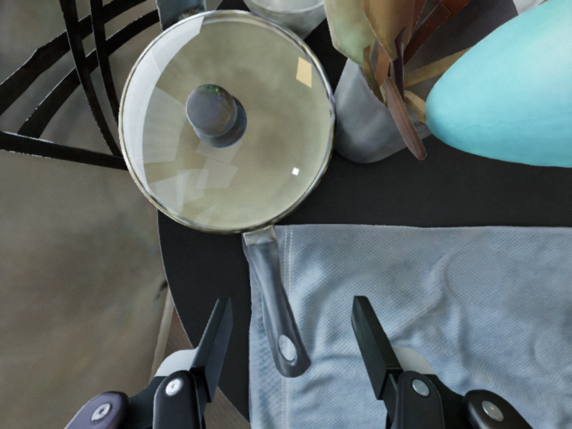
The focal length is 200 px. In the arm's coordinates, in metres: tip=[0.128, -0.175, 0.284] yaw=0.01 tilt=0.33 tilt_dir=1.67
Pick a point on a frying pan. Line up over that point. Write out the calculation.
Frying pan: at (275, 294)
Going straight down, the gripper lands at: (291, 240)
Error right in the picture: about -0.021 m
Error up in the picture: about -0.055 m
Picture right, in the arm's axes = (cos(yaw), sin(yaw)) = (cos(0.01), sin(0.01)) = (1.000, 0.010)
Picture up, in the arm's axes = (-sin(yaw), cos(yaw)) = (-0.010, 1.000)
Move = error right * picture right + error up * picture up = -0.021 * (1.000, 0.010) + (-0.055) * (-0.010, 1.000) = (-0.020, -0.055) m
Target = tip + move = (0.128, -0.175) + (-0.020, -0.055) = (0.108, -0.230) m
Distance to move = sqrt((-0.020)^2 + (-0.055)^2) = 0.059 m
Already lined up (within 0.02 m)? 0.059 >= 0.02, so no
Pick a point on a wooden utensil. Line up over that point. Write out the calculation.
Wooden utensil: at (416, 144)
Going straight down, the gripper lands at: (291, 240)
Error right in the picture: about 0.071 m
Error up in the picture: about 0.092 m
Picture right, in the arm's axes = (cos(yaw), sin(yaw)) = (cos(0.01), sin(0.01)) = (1.000, 0.010)
Picture up, in the arm's axes = (-sin(yaw), cos(yaw)) = (-0.010, 1.000)
Move = error right * picture right + error up * picture up = 0.071 * (1.000, 0.010) + 0.092 * (-0.010, 1.000) = (0.070, 0.093) m
Target = tip + move = (0.128, -0.175) + (0.070, 0.093) = (0.198, -0.082) m
Distance to move = sqrt(0.070^2 + 0.093^2) = 0.116 m
Already lined up (within 0.02 m)? 0.116 >= 0.02, so no
